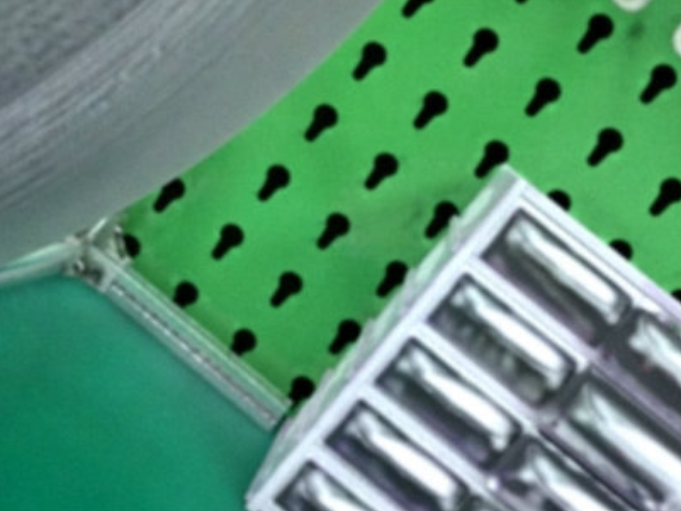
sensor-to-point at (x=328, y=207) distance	691 mm
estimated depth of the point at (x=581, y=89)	667 mm
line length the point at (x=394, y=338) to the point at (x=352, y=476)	76 mm
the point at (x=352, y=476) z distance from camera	549 mm
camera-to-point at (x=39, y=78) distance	155 mm
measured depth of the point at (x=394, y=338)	536 mm
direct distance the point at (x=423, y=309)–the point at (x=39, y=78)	391 mm
